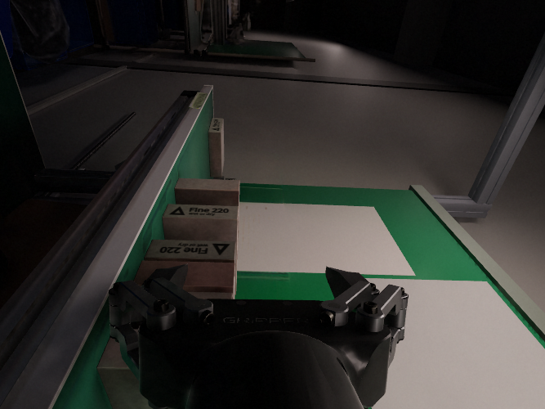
[request] Find the depth of the rectangular block at x=218, y=128. Give it in inches. Return JSON.
[reply] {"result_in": 24}
[request] Find the depth of pixel x=113, y=390. Give it in inches. Return JSON.
[reply] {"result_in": 7}
[request] Find the depth of pixel x=540, y=140. Give it in inches. Return JSON.
[reply] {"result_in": 59}
[request] Find the depth of pixel x=100, y=209. Give it in inches. Return JSON.
[reply] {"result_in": 10}
